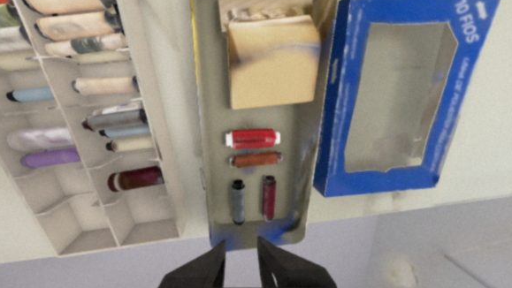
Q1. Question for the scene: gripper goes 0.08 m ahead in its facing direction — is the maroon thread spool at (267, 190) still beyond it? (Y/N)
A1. N

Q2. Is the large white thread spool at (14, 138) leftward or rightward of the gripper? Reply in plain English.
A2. It's left for the large white thread spool at (14, 138).

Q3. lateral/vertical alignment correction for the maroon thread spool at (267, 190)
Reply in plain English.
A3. Shift it 0.032 m right and 0.029 m up.

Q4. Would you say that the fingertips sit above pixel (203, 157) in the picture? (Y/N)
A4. N.

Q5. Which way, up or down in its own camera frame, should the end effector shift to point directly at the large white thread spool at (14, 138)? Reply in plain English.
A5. Up, toward the large white thread spool at (14, 138).

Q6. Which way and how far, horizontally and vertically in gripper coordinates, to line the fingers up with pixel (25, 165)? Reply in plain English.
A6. Aligning the claw with pixel (25, 165) in the tool frame takes 0.204 m left and 0.066 m up.

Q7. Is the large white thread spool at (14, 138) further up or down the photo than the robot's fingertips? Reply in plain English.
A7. The large white thread spool at (14, 138) is further up in the photo.

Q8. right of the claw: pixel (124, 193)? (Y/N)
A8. N

